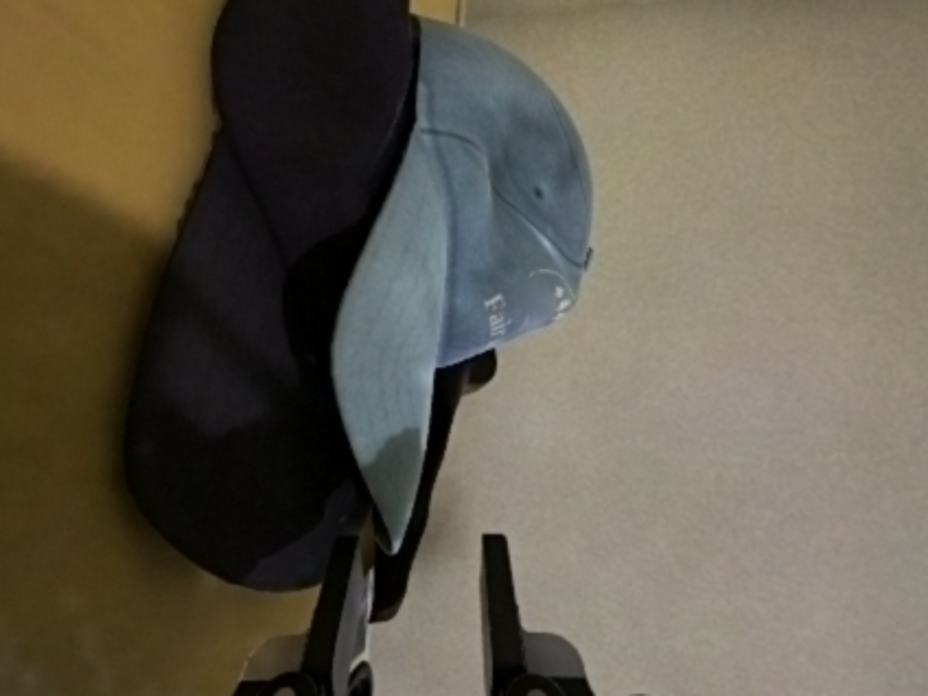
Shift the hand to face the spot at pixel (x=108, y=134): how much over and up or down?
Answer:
7.6 cm left and 11.5 cm up
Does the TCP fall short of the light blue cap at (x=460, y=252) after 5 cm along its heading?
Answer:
yes
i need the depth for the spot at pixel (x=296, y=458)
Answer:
approx. 15.4 cm
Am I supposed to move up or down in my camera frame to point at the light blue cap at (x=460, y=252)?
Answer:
up
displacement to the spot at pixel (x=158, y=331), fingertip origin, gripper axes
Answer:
7.0 cm left, 6.5 cm up and 1.2 cm forward
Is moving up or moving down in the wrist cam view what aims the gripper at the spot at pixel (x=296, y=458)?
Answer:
up
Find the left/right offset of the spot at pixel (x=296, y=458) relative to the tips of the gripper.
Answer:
4.2 cm left
